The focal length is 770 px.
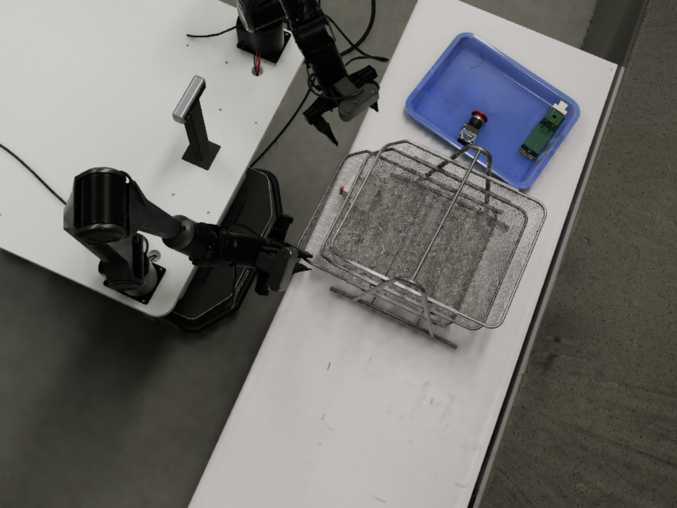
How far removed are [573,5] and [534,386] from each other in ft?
5.69

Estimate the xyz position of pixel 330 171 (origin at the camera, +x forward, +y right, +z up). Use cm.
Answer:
(240.4, -2.5, 26.0)

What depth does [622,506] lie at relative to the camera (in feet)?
4.38

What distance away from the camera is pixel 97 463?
2107 mm

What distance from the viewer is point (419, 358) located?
4.871ft

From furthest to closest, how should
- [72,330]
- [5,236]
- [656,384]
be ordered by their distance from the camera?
[72,330] > [5,236] > [656,384]

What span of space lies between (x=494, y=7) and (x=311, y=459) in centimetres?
181.4

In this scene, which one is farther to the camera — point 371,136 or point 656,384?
point 371,136

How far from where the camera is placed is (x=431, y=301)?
132.3cm

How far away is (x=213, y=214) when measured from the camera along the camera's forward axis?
1544 millimetres

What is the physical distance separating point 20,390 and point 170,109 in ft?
3.35

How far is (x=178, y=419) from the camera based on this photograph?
7.070 ft

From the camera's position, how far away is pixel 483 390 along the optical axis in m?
1.47

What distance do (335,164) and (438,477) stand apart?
1.23 m

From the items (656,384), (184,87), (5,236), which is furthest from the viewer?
(184,87)

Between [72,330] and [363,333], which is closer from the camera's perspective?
[363,333]

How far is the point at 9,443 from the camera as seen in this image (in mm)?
2109

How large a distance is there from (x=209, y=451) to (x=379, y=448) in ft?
2.78

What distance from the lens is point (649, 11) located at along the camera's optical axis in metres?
1.64

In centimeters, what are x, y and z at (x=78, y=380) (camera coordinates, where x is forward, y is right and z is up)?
(216.9, -72.8, -35.4)

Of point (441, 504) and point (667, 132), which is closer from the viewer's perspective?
point (441, 504)

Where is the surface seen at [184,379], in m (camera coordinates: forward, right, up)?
(2.188, -0.436, -0.354)

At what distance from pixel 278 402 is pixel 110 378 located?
0.91 metres
